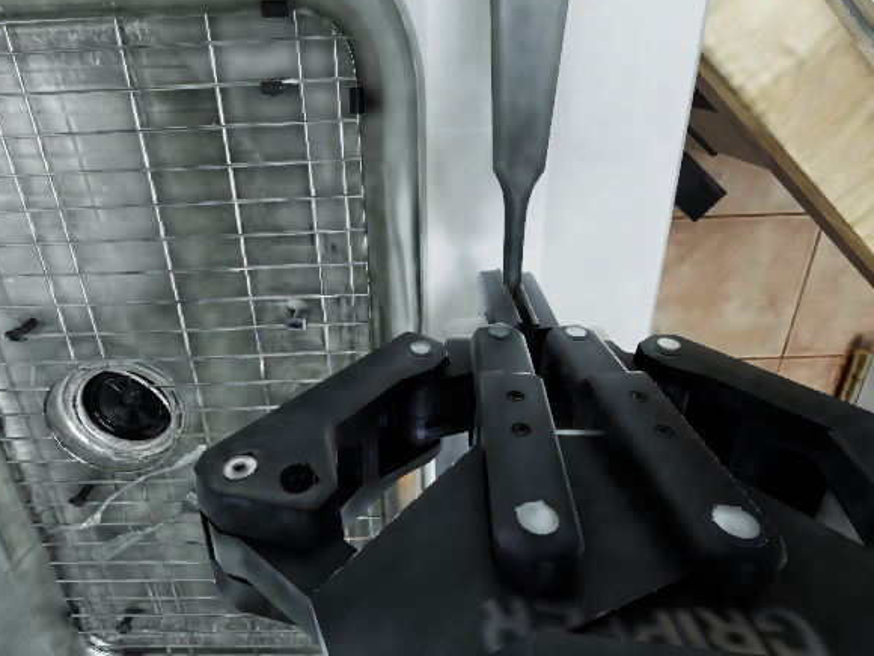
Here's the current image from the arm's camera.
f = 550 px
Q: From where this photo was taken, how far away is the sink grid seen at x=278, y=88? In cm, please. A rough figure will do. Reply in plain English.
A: I'd say 38 cm.
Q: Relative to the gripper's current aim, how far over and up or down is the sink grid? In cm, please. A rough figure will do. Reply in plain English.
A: Adjust 12 cm left and 4 cm up.
